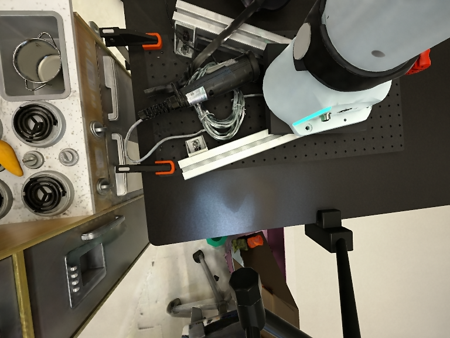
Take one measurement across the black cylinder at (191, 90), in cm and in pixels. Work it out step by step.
True size ≈ 24.7 cm
Opposite edges: (138, 113), (257, 63)
Size in the image = √((257 - 138)² + (113 - 63)²) = 129 px
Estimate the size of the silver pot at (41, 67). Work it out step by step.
True size ≈ 14.3 cm
Opposite edges: (34, 37), (40, 87)
Size in the image = √((40 - 34)² + (87 - 37)²) = 50 px
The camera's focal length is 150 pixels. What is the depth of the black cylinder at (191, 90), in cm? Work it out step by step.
Depth = focal length × true size / size in the image = 150 × 24.7 / 129 = 28.7 cm
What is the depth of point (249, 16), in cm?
29.2
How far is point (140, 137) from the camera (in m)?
0.334
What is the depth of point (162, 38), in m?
0.323
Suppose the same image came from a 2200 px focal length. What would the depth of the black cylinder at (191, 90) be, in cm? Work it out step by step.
Depth = focal length × true size / size in the image = 2200 × 24.7 / 129 = 421.2 cm
